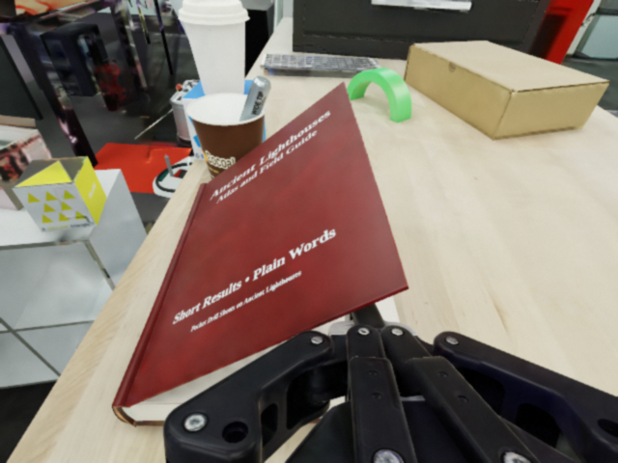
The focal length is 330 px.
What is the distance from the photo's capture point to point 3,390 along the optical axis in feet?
3.47

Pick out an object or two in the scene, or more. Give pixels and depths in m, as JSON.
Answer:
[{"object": "yellow box", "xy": [49, 198], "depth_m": 0.685}, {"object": "green arch block", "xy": [398, 87], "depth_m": 0.606}, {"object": "brown cardboard box", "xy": [500, 104], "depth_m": 0.551}, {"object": "marker", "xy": [251, 104], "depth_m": 0.359}, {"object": "white cup", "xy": [219, 67], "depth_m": 0.400}, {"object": "dark grey keyboard", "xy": [278, 61], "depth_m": 0.814}]

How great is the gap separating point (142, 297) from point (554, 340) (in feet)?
1.23

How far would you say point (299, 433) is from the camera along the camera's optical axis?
226mm

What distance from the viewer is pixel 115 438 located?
220 millimetres

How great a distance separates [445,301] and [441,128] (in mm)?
409

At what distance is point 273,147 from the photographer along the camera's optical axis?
315 mm

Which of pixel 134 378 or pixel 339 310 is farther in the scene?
pixel 134 378

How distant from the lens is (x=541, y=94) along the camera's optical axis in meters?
0.54

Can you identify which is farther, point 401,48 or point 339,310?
point 401,48

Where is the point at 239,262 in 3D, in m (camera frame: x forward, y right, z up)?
(0.218, -0.046, -0.021)

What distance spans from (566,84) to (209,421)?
72.5cm

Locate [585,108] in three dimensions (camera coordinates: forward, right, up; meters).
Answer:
(0.600, 0.509, 0.227)

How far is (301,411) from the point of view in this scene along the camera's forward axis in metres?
0.11

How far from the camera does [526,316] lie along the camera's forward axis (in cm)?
30.5

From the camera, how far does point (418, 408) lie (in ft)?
0.28

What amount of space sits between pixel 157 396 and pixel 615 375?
13.84 inches

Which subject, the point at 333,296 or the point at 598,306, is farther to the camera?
the point at 598,306
